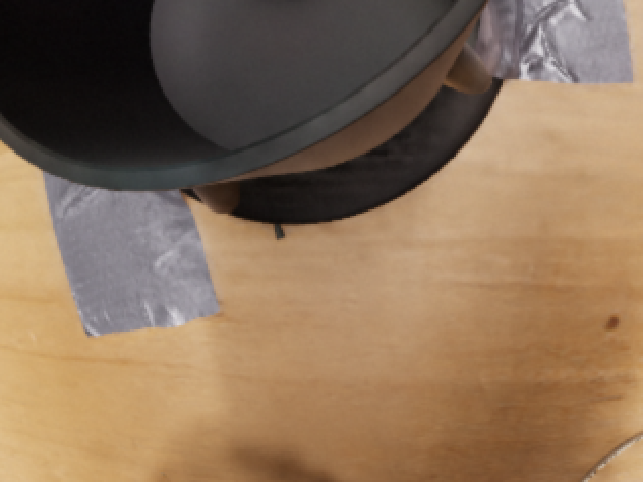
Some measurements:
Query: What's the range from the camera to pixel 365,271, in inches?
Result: ~4.6 inches.
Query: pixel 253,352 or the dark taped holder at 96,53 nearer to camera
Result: The dark taped holder at 96,53.
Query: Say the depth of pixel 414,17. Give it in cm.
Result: ~9.9 centimeters.
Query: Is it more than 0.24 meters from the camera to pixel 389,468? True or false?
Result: False.
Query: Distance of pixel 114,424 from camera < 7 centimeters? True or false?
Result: False.
